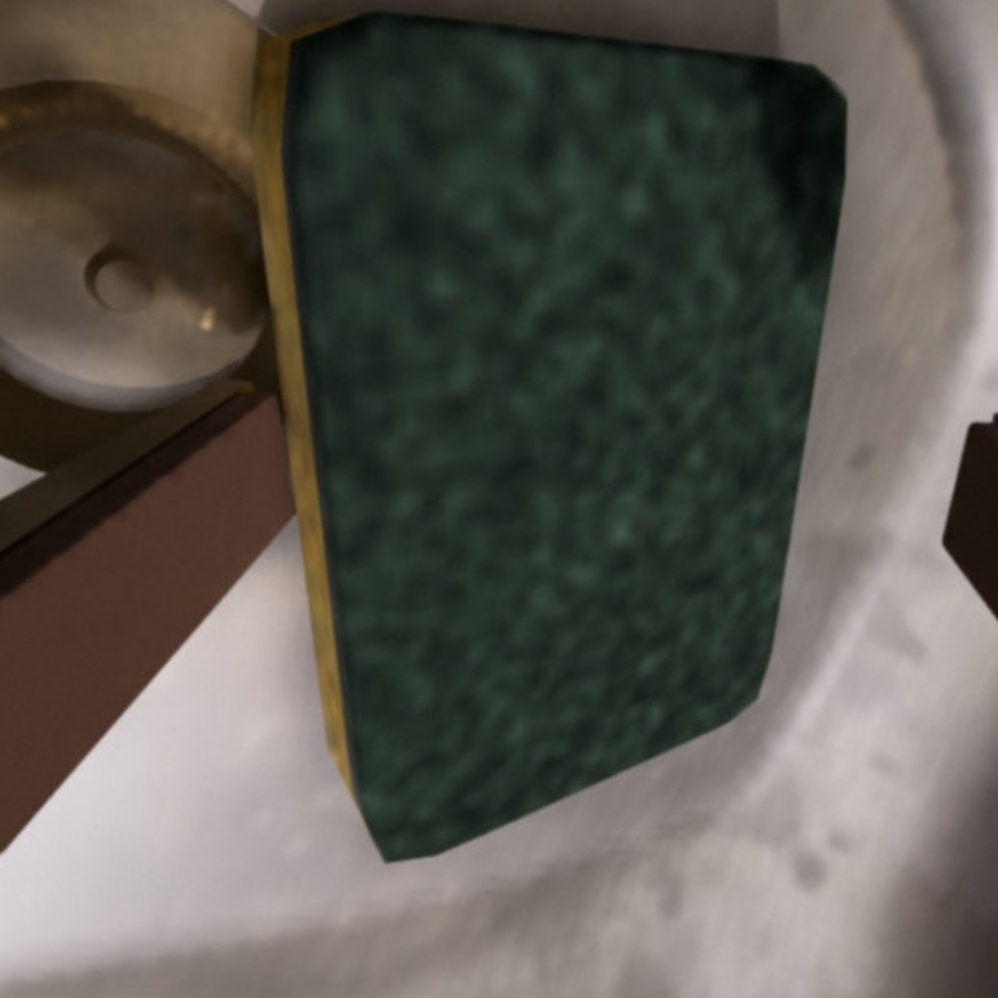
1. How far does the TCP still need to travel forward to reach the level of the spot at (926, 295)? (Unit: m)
Around 0.090 m.
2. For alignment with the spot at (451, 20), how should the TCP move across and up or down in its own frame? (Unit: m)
Left by 0.017 m, then up by 0.044 m.
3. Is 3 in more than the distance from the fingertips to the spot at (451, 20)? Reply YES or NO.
YES.
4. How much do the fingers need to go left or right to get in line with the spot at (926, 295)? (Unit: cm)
Right by 6.4 cm.
